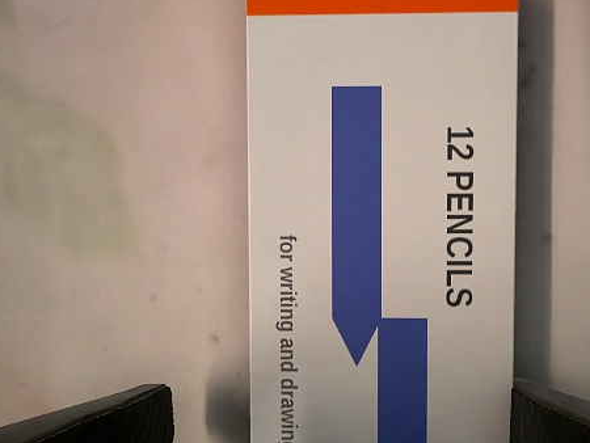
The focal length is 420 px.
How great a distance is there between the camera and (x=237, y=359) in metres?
0.095

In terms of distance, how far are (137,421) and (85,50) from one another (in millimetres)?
78

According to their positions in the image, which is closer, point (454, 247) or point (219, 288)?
point (454, 247)

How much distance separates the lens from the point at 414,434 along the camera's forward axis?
7.2 cm

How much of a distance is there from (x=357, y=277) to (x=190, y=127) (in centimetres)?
5.0

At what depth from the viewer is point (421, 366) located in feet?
0.237

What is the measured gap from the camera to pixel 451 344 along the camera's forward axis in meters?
0.071

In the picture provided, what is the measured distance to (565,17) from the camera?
0.083 meters

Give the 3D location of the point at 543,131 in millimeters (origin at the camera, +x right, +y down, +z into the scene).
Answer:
(53, -19, 84)

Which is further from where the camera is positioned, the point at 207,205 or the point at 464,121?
the point at 207,205

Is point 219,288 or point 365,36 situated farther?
point 219,288

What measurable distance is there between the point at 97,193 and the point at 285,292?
51mm

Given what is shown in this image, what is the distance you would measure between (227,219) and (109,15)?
0.168 ft

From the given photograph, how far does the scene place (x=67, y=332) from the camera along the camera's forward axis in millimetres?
101

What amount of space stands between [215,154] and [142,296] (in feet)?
0.118

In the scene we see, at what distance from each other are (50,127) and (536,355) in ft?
0.388

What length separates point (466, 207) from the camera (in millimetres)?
71

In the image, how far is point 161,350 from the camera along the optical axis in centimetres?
9.8

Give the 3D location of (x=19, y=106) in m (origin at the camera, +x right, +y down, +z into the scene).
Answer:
(-0.060, -0.025, 0.103)

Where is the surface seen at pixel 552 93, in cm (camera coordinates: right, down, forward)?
(5.5, -2.7, 8.4)

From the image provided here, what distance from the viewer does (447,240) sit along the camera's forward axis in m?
0.072
